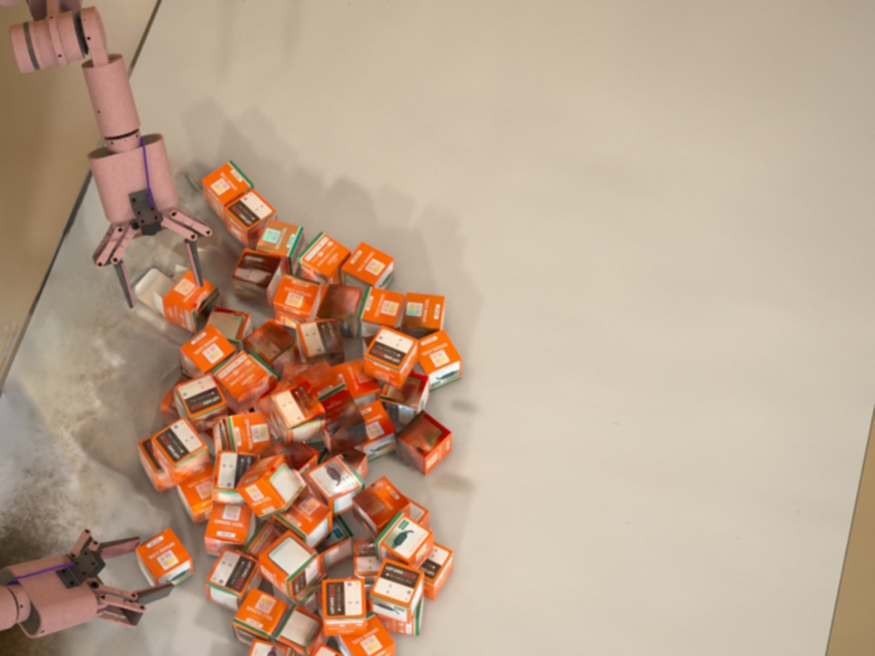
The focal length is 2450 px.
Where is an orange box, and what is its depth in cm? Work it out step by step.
Position in the image: (163, 557)
Edge pixels: (150, 538), (179, 584)
Span in the image = √((179 - 150)² + (584 - 538)²) = 54 px
Actual span ≈ 6.6 cm
Depth = focal length × actual span / span in the image = 2450 × 6.6 / 54 = 299.4 cm
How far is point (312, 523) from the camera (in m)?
2.84
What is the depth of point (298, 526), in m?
2.84
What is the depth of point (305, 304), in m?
3.05
